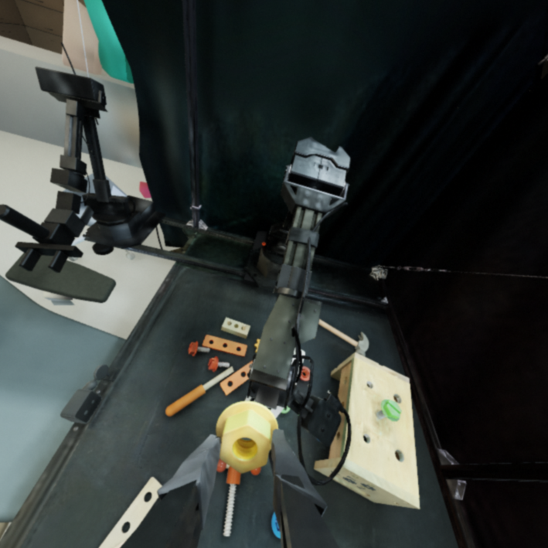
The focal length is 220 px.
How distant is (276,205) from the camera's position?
2.519 feet

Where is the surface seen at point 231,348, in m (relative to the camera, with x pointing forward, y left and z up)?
(0.550, 0.110, -0.189)

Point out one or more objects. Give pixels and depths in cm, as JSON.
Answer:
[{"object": "toy hammer", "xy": [362, 348], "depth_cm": 62.4}, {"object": "yellow nut", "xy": [233, 447], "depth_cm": 11.1}, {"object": "cream strip", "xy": [135, 508], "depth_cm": 34.8}, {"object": "orange strip", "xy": [218, 346], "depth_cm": 54.6}]

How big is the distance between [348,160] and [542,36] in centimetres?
48.3

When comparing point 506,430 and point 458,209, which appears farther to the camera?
point 458,209

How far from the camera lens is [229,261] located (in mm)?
757

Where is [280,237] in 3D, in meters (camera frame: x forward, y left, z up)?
(0.621, -0.017, 0.106)

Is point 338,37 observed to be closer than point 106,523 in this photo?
No

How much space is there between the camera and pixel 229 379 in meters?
0.50

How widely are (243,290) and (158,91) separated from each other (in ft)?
2.04

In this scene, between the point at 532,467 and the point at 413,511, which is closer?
the point at 532,467

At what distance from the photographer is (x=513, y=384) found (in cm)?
41.2

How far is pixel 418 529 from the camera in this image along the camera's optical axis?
42.0 centimetres

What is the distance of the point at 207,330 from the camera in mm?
574

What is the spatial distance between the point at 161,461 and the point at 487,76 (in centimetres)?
100.3

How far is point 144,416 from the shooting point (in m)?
0.43

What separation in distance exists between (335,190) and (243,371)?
1.454ft

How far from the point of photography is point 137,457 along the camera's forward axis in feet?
1.28
